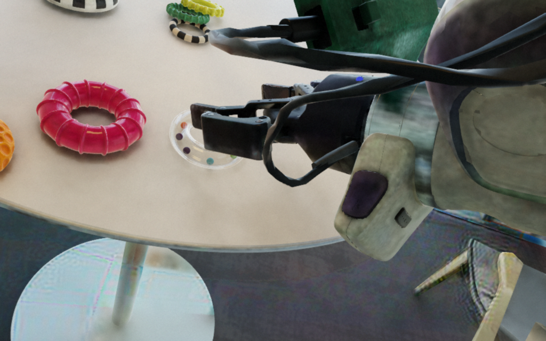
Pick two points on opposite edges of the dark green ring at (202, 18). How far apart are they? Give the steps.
Physical size ≈ 6.1 cm
Edges: (166, 6), (207, 22)
Size in the image = √((207 − 166)² + (22 − 6)²) = 44 px
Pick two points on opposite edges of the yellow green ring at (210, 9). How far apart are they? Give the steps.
Physical size ≈ 6.6 cm
Edges: (180, 1), (224, 11)
Size in the image = √((224 − 180)² + (11 − 1)²) = 45 px
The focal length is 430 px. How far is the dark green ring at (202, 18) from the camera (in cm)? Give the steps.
Distance = focal length × physical size / size in the image = 430 × 6.1 / 44 = 59.6 cm
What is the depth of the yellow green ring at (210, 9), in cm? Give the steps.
Distance = focal length × physical size / size in the image = 430 × 6.6 / 45 = 63.1 cm
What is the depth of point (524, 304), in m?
1.52
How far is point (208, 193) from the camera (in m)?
0.42
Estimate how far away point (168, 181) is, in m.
0.41
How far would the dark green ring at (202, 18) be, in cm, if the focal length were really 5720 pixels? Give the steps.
Distance = focal length × physical size / size in the image = 5720 × 6.1 / 44 = 793.0 cm
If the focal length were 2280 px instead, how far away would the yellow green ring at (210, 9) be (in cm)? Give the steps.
Distance = focal length × physical size / size in the image = 2280 × 6.6 / 45 = 334.4 cm
